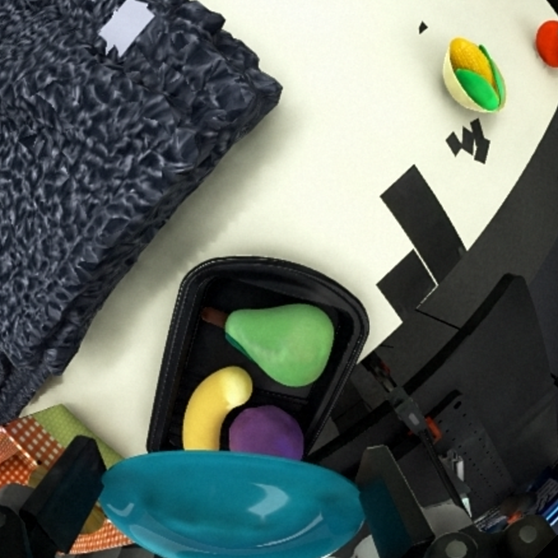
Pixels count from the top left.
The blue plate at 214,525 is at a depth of 8 cm.
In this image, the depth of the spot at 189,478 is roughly 8 cm.
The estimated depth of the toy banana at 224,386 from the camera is 20 cm.
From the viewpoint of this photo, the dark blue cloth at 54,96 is 11 cm away.
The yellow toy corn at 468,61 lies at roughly 17 cm from the camera.
